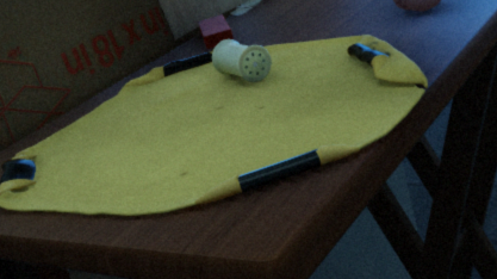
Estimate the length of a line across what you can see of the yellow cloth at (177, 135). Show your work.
Actual size ≈ 28.8 cm
Edge pixels: (0, 184), (420, 69)
Size in the image = √((420 - 0)² + (184 - 69)²) = 435 px
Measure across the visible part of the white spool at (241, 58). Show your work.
Actual size ≈ 2.4 cm
Edge pixels: (238, 75), (244, 45)
Size in the image = √((244 - 238)² + (75 - 45)²) = 31 px
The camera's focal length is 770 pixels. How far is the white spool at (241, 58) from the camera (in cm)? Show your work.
Depth = focal length × actual size / size in the image = 770 × 2.4 / 31 = 59.6 cm
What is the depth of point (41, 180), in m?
0.521
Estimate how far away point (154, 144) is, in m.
0.527
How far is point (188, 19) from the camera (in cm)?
84.3
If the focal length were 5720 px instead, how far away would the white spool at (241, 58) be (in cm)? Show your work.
Depth = focal length × actual size / size in the image = 5720 × 2.4 / 31 = 442.8 cm
